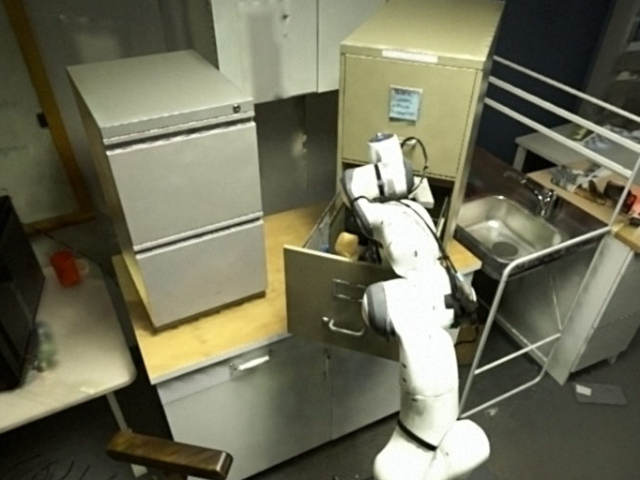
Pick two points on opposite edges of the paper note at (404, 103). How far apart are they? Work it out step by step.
True span ~ 7.4 cm
Edges: (402, 118), (407, 90)
Span in pixels = sqrt((407 - 402)**2 + (118 - 90)**2) = 28 px
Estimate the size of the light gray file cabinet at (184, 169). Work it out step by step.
True span ~ 78.6 cm
Edges: (150, 55), (227, 307)
Span in pixels = sqrt((227 - 150)**2 + (307 - 55)**2) = 264 px
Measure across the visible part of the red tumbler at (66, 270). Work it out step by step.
True span ~ 14.6 cm
Edges: (58, 251), (72, 285)
Span in pixels = sqrt((72 - 58)**2 + (285 - 251)**2) = 37 px
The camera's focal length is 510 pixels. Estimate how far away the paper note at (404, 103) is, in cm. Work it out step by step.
Depth = focal length * true span / span in pixels = 510 * 7.4 / 28 = 134.8 cm
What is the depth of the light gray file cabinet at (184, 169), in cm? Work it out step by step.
Depth = focal length * true span / span in pixels = 510 * 78.6 / 264 = 151.8 cm
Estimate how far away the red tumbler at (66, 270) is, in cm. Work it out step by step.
Depth = focal length * true span / span in pixels = 510 * 14.6 / 37 = 201.2 cm
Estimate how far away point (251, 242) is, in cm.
155.6
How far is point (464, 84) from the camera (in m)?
1.322
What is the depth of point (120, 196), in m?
1.268
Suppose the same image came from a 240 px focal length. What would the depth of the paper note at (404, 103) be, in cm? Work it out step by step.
Depth = focal length * true span / span in pixels = 240 * 7.4 / 28 = 63.4 cm
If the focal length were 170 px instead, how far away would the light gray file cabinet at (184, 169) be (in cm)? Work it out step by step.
Depth = focal length * true span / span in pixels = 170 * 78.6 / 264 = 50.6 cm
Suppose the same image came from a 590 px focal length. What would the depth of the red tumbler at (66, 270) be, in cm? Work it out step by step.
Depth = focal length * true span / span in pixels = 590 * 14.6 / 37 = 232.8 cm
